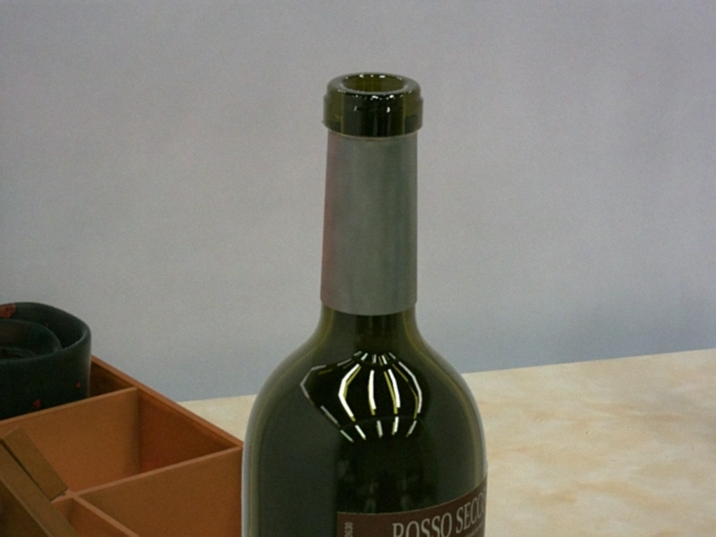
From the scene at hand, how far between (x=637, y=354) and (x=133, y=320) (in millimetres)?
285

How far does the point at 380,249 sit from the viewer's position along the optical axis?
716mm

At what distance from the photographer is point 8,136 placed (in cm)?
119.5

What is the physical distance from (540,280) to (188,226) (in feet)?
0.652

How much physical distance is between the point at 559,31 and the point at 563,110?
1.69 inches

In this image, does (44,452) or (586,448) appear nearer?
(44,452)

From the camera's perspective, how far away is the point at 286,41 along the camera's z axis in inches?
48.16

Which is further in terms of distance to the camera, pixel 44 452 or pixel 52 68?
pixel 52 68

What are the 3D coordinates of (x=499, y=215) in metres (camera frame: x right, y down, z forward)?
(0.074, -0.028, 1.291)

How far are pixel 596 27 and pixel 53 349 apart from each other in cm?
33.8

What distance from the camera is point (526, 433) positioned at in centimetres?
121.2

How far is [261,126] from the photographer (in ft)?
4.048

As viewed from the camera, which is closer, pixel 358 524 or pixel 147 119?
pixel 358 524

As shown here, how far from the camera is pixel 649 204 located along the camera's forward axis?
1.316 m

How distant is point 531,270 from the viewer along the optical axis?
130.7cm

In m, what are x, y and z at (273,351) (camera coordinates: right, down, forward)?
(-0.044, 0.043, 1.276)

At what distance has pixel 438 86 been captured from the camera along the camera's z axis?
125.6 centimetres
